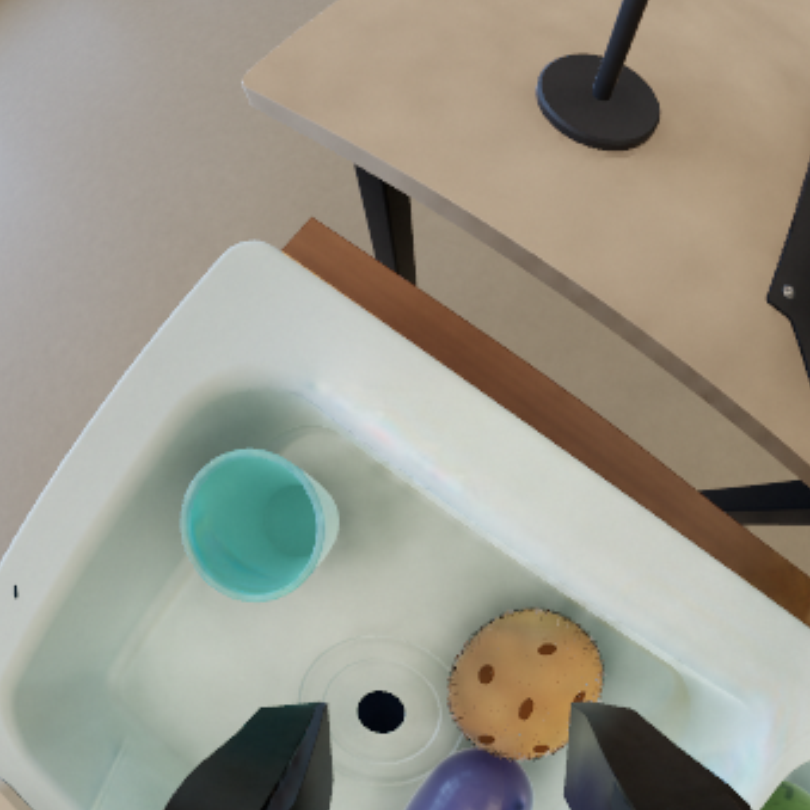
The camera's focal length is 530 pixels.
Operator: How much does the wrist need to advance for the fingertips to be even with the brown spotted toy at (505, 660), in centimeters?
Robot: ~6.2 cm
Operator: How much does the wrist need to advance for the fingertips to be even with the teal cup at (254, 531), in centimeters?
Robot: ~8.4 cm
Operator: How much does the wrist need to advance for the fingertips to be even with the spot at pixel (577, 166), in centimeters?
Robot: ~16.8 cm
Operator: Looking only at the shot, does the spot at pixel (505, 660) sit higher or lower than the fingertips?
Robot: Higher
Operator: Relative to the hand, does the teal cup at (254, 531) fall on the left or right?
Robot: Left
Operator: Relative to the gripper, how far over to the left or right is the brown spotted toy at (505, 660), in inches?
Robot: 0.8 in to the right
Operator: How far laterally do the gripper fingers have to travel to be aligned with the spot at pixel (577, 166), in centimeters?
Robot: 7.6 cm to the right
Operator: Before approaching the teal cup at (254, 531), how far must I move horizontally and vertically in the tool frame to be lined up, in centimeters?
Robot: 6.6 cm to the left, 2.7 cm up
